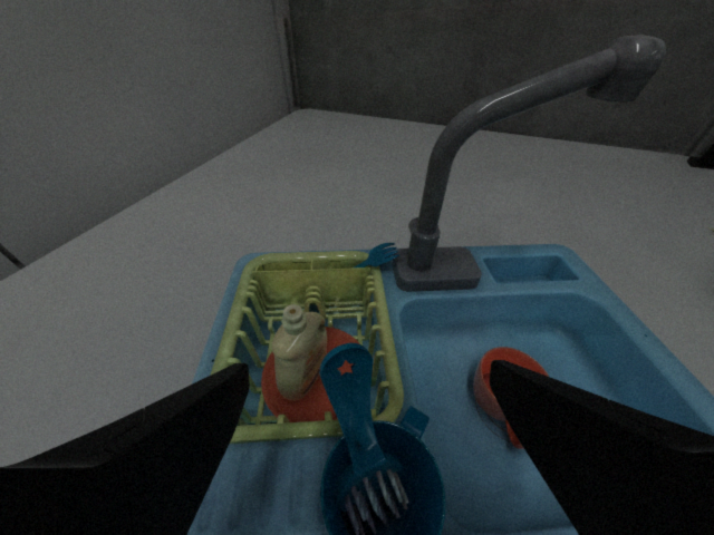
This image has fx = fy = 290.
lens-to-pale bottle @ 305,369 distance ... 227 mm
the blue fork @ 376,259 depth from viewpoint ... 296 mm
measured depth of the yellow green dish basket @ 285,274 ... 294 mm
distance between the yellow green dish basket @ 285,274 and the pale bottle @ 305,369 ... 105 mm
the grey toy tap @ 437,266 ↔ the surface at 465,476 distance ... 175 mm
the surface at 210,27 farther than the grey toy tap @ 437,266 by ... 356 mm
